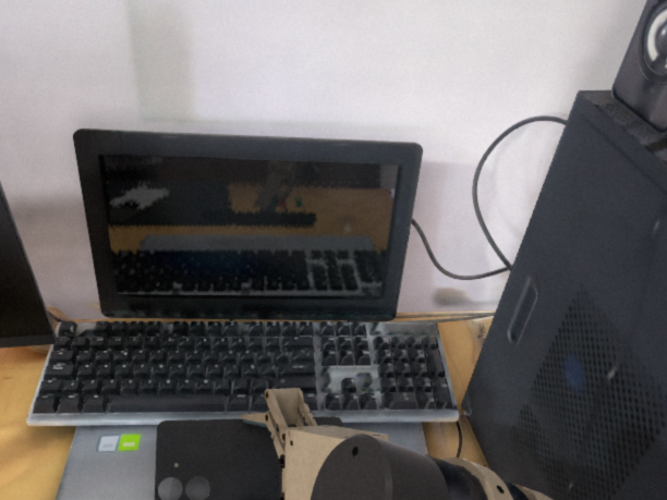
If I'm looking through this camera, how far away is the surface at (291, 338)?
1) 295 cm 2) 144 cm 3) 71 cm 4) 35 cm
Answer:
3
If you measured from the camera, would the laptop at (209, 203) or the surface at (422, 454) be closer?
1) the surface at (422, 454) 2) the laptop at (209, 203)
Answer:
1
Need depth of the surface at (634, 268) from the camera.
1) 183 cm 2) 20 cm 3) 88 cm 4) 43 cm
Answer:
4
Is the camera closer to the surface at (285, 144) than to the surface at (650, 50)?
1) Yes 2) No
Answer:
2
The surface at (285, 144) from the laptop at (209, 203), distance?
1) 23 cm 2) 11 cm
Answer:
2
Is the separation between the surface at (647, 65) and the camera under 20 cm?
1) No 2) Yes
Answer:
1
